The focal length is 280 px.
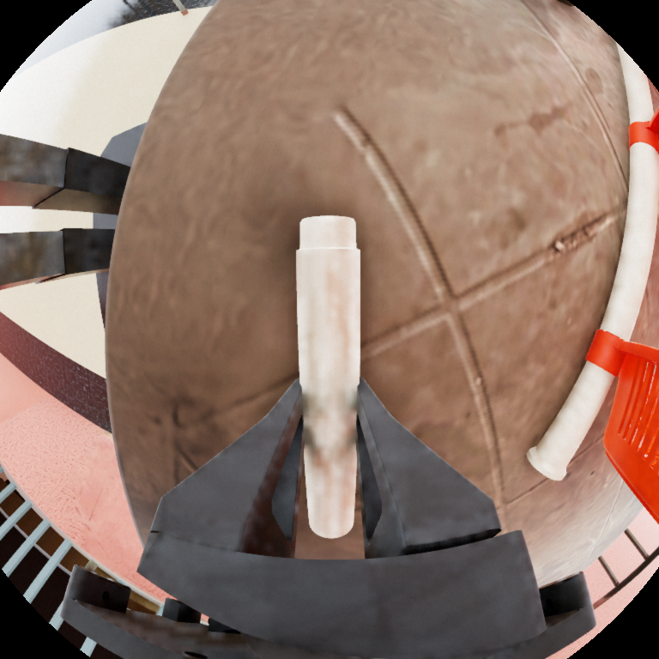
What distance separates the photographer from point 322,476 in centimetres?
10.5

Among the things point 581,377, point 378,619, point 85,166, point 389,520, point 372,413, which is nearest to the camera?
point 378,619

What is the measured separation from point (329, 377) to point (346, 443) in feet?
0.098

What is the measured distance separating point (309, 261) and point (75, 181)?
0.322 meters

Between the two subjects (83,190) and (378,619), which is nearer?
(378,619)

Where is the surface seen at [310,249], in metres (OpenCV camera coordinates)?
(-0.006, -0.025, 0.085)

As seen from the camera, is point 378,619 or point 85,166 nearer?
point 378,619

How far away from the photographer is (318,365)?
0.093 m

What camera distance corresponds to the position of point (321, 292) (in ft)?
0.284

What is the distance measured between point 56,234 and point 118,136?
545 millimetres

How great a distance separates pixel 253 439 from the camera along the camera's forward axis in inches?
2.57

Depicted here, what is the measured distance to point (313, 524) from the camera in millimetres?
118

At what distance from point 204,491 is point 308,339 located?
0.058 meters

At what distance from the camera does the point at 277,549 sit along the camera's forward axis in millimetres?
57

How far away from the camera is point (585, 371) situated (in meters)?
0.115

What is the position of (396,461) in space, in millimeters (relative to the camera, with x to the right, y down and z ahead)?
(15, 29, 56)

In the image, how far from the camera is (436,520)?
3.8 cm
